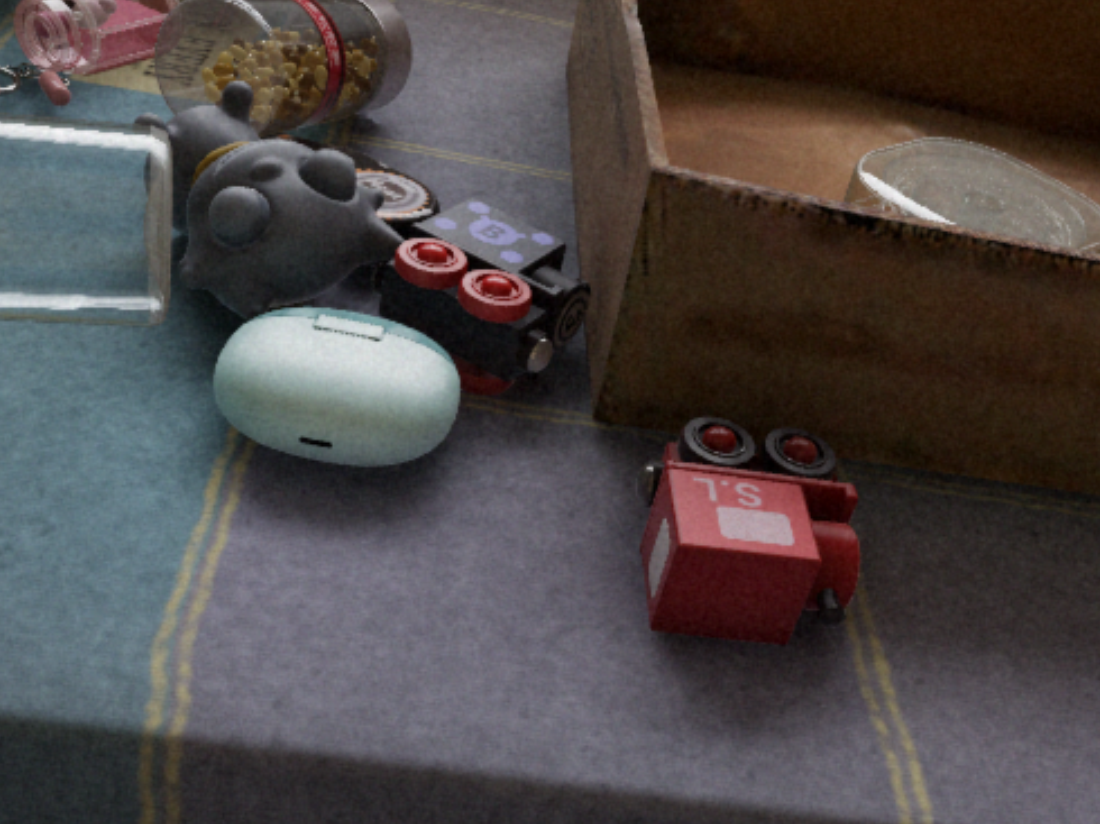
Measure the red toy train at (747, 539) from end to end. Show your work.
Real span ≈ 5.1 cm
Edges: (747, 431), (747, 641)
Apparent span = 641 - 431 = 210 px
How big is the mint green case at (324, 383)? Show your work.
Real span ≈ 5.8 cm
Edges: (218, 362), (457, 410)
Apparent span = √((457 - 218)² + (410 - 362)²) = 244 px
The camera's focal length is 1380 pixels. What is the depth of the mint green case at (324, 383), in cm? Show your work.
Depth = focal length × real span / apparent span = 1380 × 5.8 / 244 = 32.8 cm
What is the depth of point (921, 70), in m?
0.559
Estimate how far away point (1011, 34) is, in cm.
55.0
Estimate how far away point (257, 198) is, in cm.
35.3
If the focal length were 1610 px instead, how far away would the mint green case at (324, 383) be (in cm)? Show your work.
Depth = focal length × real span / apparent span = 1610 × 5.8 / 244 = 38.3 cm
